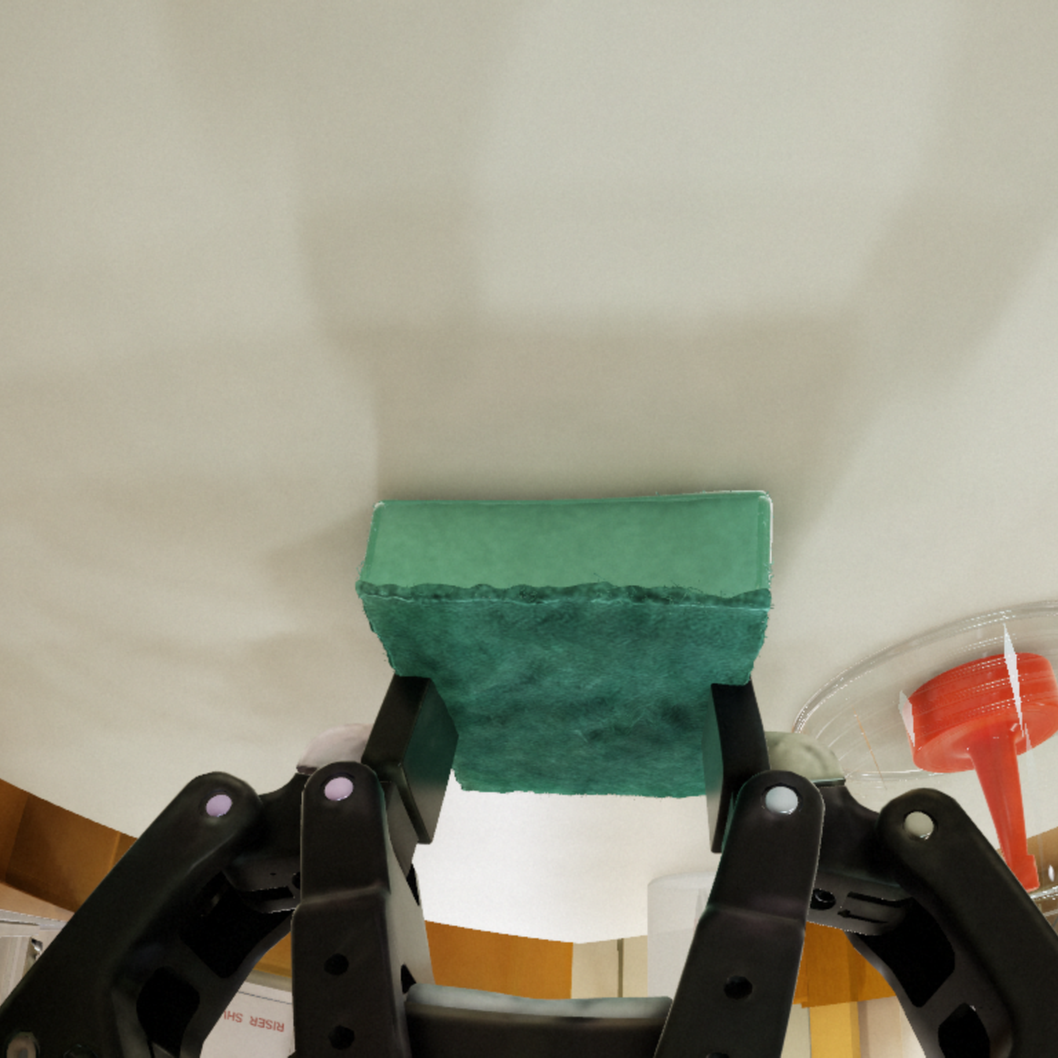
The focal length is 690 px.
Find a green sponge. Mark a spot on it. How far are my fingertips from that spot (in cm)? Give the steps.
Where the fingertips would meet: pixel (577, 655), depth ≈ 13.3 cm
Green sponge: pixel (546, 620), depth ≈ 9.7 cm
Ahead = object depth - fingertip depth = 9.7 - 13.3 = -3.6 cm
Right of the fingertips ≈ -0.2 cm
Down from the fingertips ≈ -1.2 cm
Distance = √(ahead² + right² + down²) = √((-3.6)² + (-0.2)² + (-1.2)²) = 3.8 cm
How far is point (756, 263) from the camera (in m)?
0.074
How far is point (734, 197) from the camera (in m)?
0.068
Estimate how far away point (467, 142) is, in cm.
6.3
